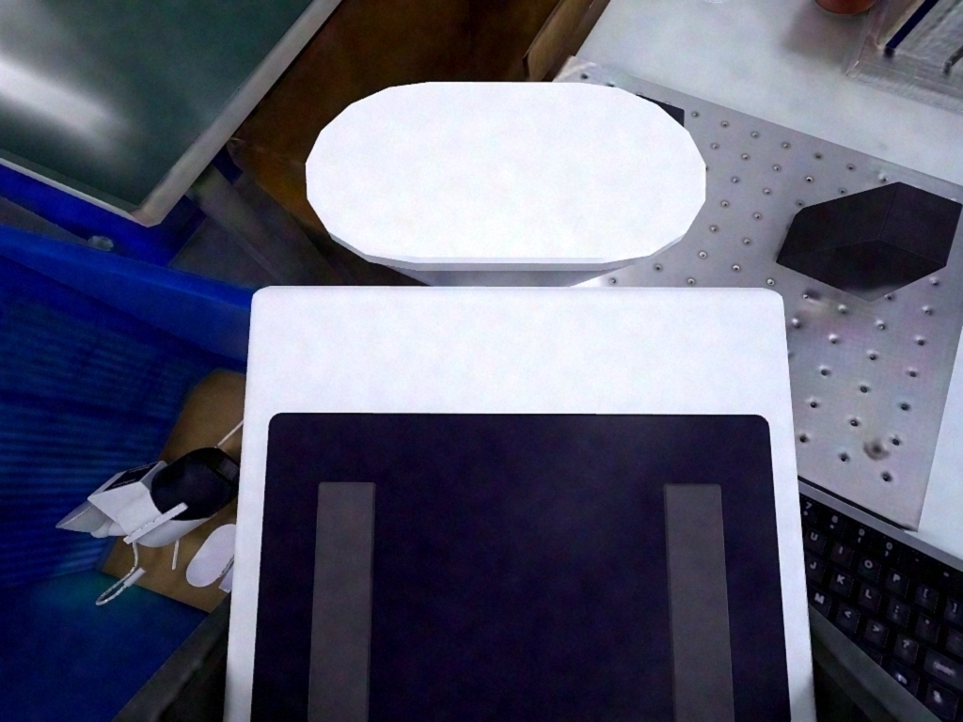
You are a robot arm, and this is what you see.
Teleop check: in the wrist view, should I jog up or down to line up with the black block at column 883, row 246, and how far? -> Up: 9.6 centimeters
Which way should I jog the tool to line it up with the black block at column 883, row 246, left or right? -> Right
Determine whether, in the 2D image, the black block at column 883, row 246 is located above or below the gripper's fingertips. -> Above
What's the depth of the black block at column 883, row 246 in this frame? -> Around 23.1 centimeters
